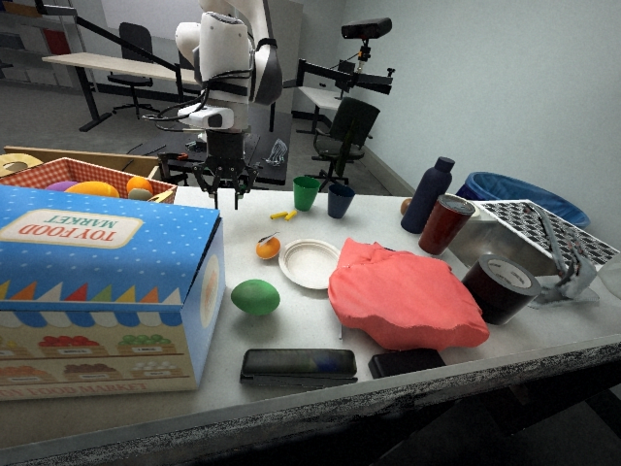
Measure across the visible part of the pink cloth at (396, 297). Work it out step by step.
True size ~ 28.6 cm
Edges: (329, 284), (481, 315)
Size in pixels = sqrt((481 - 329)**2 + (315 - 284)**2) = 155 px
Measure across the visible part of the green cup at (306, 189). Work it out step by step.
True size ~ 10.5 cm
Edges: (306, 176), (306, 211)
Size in pixels = 211 - 176 = 35 px
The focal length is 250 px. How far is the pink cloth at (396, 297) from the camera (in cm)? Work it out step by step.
Distance from the camera = focal length * true size / size in pixels = 250 * 28.6 / 155 = 46.1 cm
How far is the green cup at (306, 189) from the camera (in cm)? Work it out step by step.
Distance from the camera = focal length * true size / size in pixels = 250 * 10.5 / 35 = 75.0 cm
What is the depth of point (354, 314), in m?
0.40
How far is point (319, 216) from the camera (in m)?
0.73
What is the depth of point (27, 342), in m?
0.23
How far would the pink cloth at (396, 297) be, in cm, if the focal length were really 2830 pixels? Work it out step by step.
Distance from the camera = focal length * true size / size in pixels = 2830 * 28.6 / 155 = 522.2 cm
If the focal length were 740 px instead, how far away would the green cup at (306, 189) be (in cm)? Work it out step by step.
Distance from the camera = focal length * true size / size in pixels = 740 * 10.5 / 35 = 222.0 cm
